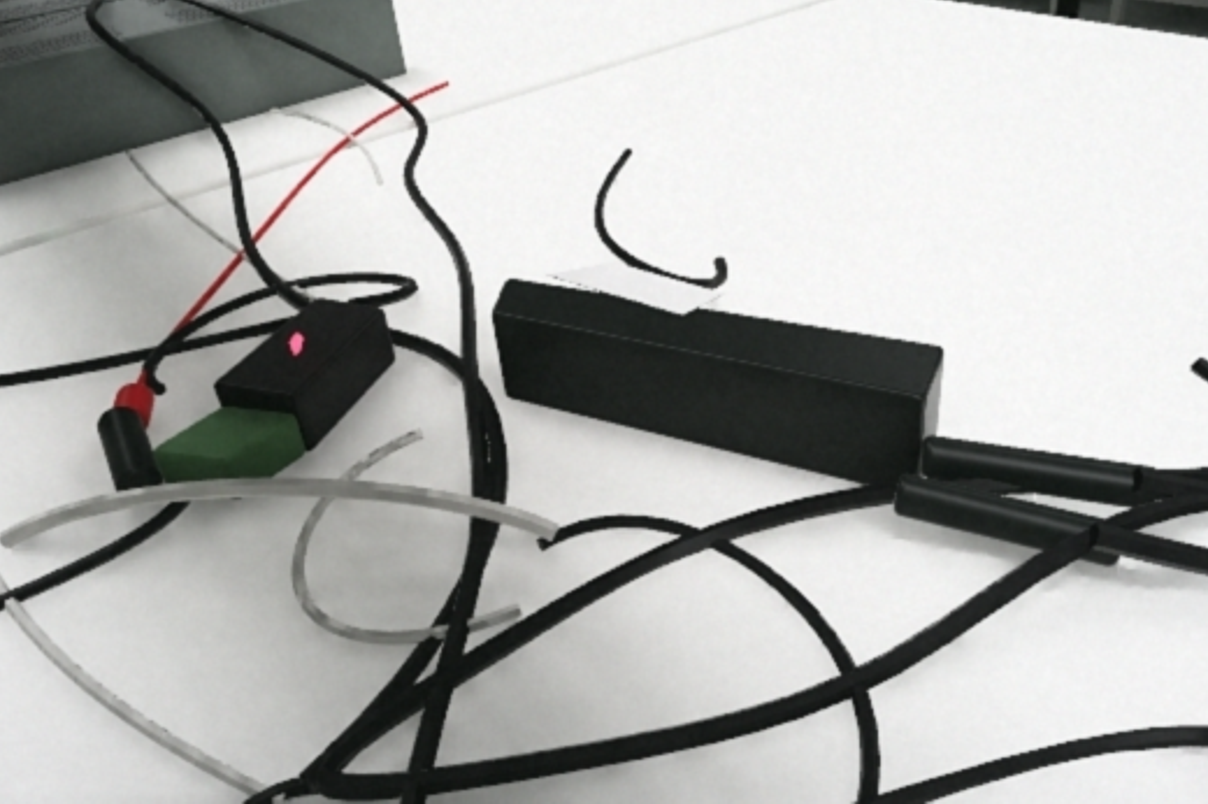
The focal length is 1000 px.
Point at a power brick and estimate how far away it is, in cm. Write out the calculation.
Position in the image: (567, 342)
Edge pixels: (492, 313), (938, 422)
Size in pixels = sqrt((938 - 492)^2 + (422 - 313)^2) = 459 px
Real size: about 12.3 cm
Depth = focal length * real size / size in pixels = 1000 * 12.3 / 459 = 26.8 cm
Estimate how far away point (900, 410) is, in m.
0.23
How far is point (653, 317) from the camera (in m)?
0.27
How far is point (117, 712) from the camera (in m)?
0.21
